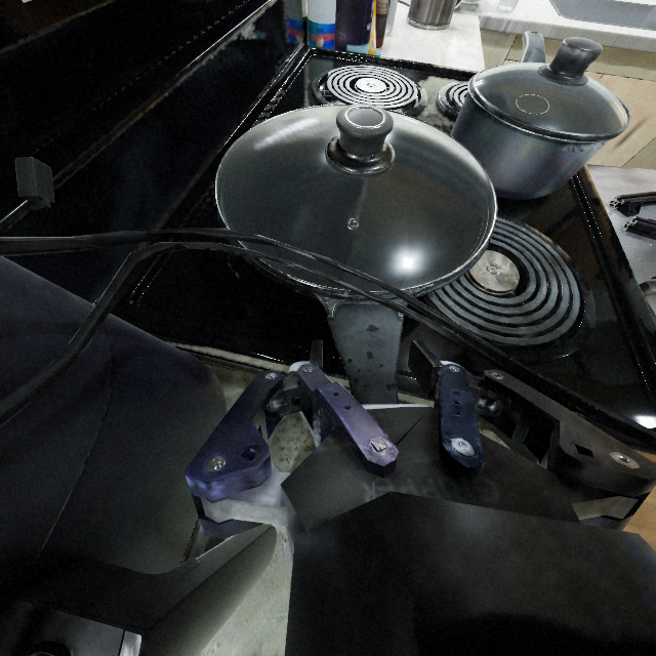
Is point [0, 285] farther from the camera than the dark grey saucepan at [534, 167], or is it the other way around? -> The dark grey saucepan at [534, 167]
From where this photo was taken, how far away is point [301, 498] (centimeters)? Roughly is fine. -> About 6 cm
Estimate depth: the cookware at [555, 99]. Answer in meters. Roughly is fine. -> About 0.26 m
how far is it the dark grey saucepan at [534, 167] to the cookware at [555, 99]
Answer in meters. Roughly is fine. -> About 0.06 m
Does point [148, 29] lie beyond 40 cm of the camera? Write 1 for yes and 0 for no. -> 0
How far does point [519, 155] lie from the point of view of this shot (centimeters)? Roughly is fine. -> About 28 cm
